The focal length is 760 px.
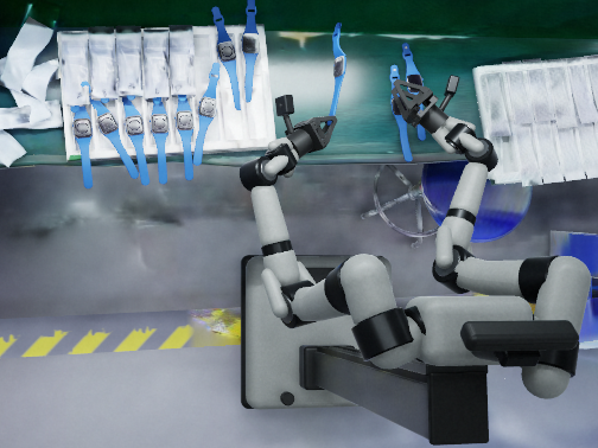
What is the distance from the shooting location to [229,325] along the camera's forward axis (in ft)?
8.28

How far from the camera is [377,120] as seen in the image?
1907mm

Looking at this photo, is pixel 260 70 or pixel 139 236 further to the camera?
pixel 139 236

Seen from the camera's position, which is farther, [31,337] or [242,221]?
[242,221]

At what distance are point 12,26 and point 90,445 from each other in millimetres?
1326

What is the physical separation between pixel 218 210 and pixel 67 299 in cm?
56.8

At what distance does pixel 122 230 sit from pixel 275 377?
69.0cm

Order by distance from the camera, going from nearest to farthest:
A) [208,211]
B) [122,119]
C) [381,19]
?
[122,119]
[381,19]
[208,211]

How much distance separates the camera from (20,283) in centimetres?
240.1

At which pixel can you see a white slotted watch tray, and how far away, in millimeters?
(237, 136), 1819 millimeters

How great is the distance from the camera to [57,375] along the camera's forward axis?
2.40m

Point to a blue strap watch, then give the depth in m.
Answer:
(337,52), 1.767 m

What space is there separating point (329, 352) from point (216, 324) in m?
0.51

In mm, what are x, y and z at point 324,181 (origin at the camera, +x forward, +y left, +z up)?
(2638, -88, 146)

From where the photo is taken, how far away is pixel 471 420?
137.8cm

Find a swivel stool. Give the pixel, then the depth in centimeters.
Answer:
(443, 183), 216.3 centimeters

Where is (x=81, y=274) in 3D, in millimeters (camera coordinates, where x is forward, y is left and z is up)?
(2442, 701, -162)

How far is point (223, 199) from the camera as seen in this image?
2.56 m

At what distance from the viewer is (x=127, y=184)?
2.50 metres

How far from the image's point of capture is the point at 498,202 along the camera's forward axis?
2.19 m
